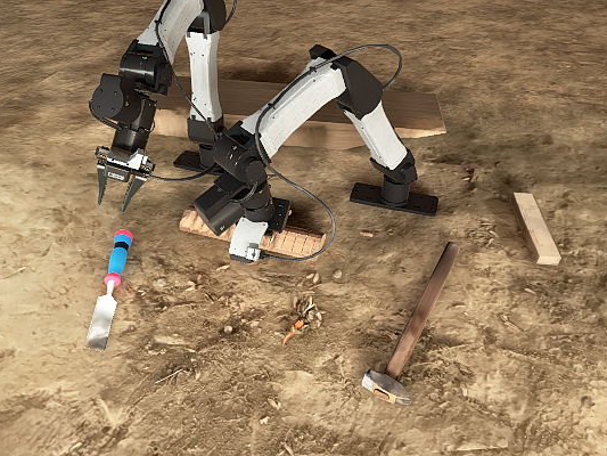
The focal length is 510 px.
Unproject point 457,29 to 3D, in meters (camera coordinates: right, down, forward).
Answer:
(0.632, -0.818, 2.127)

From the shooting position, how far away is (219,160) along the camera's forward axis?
2.668ft

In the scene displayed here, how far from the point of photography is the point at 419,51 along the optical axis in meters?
1.934

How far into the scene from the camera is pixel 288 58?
1869 mm

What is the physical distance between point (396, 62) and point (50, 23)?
1438mm

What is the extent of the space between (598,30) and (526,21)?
0.918 feet

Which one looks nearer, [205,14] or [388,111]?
[205,14]

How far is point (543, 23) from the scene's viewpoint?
2.193 meters

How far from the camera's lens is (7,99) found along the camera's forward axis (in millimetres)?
1592

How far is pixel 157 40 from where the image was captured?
0.911m

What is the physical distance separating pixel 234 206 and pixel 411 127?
66.7 centimetres

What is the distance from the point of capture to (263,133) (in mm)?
795

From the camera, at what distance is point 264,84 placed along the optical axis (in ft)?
4.961

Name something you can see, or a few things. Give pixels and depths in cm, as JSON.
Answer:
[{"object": "light wooden stick", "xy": [547, 253], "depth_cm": 105.2}, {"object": "chisel", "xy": [105, 306], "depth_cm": 92.6}, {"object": "hammer", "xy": [393, 367], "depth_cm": 84.1}]

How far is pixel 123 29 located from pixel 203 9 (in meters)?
1.231

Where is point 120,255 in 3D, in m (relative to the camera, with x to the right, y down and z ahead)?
(-0.360, 0.054, 1.003)

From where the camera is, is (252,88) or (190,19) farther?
(252,88)

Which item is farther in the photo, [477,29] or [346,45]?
[477,29]
